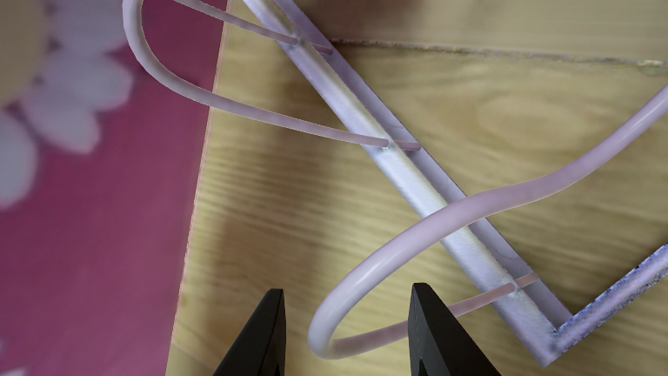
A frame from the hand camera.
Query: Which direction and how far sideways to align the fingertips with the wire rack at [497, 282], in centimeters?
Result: 7.1 cm right.
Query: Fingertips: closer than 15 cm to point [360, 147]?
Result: Nope.
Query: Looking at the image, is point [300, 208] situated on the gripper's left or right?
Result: Left.
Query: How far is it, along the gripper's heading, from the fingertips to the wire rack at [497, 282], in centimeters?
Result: 8.8 cm.
